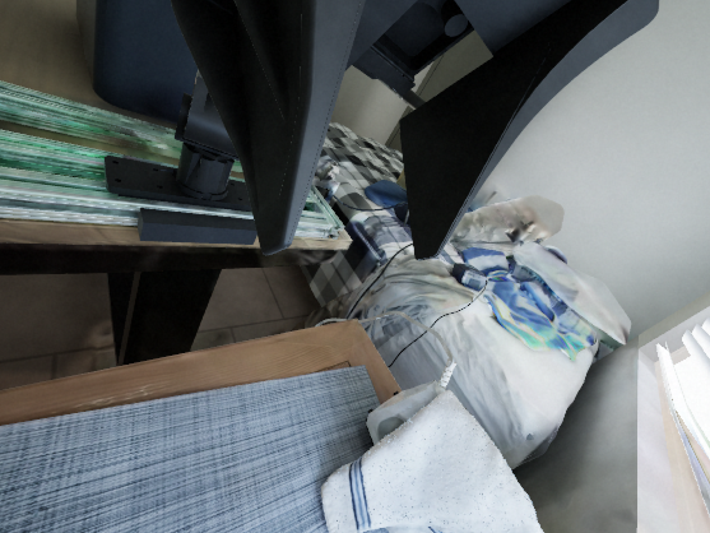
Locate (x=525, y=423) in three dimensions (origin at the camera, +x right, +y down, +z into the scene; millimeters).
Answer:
(430, 389, 685)

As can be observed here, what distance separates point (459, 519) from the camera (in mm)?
321

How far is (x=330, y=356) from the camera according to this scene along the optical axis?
506 mm

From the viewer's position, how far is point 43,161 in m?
0.349

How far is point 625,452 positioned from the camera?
59.5cm

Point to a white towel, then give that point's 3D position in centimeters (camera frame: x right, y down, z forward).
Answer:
[421, 503], at (8.2, 27.7, 33.9)

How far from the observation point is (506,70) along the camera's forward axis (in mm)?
105

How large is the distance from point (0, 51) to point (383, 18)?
2.533 feet

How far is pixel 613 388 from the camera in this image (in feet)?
3.286

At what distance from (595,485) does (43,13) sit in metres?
1.601

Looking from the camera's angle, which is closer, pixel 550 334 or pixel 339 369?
pixel 339 369

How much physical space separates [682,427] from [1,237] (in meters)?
1.162

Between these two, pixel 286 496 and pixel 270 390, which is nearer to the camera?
pixel 286 496

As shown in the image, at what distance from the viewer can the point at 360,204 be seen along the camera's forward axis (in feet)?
3.680

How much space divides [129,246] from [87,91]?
380mm

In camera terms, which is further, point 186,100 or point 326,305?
point 326,305

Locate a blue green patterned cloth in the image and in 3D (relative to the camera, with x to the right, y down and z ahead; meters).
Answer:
[525, 328], at (0.657, 0.233, 1.031)

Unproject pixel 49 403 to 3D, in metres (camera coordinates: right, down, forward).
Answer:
(-0.294, 0.132, 0.306)

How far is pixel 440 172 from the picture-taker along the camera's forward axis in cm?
12.5
